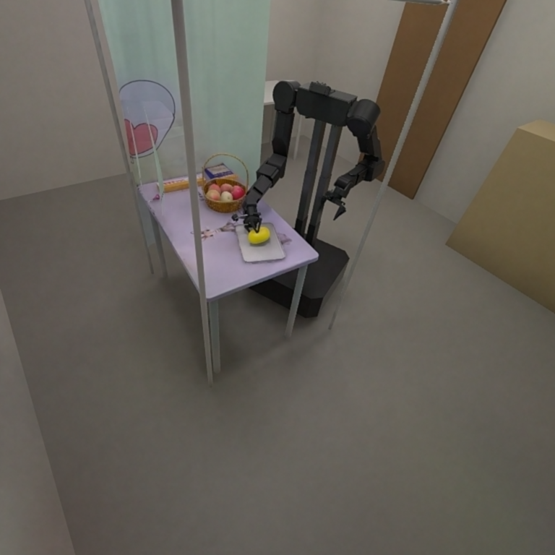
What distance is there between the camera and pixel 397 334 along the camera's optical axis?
225.6 centimetres

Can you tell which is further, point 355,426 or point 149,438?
point 355,426

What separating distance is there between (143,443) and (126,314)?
0.855 metres

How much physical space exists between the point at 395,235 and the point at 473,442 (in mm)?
1871

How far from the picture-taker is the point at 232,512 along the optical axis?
144.7 centimetres

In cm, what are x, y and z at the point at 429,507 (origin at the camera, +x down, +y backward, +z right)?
(111.3, -154.2, 73.6)

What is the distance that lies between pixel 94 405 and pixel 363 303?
184.9 centimetres

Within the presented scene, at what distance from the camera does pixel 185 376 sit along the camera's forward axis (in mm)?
1874

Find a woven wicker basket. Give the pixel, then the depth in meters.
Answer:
[225,205], 1.742 meters

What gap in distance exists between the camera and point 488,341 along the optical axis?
2304 millimetres

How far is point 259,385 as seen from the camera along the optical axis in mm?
1882

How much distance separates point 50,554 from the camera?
109.2 centimetres

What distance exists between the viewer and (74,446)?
5.125ft

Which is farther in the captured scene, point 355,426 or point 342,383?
point 342,383

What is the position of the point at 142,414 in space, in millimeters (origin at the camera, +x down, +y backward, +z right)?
(730, -1699, -722)

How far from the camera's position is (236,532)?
1399 millimetres

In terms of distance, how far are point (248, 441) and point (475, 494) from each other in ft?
3.842
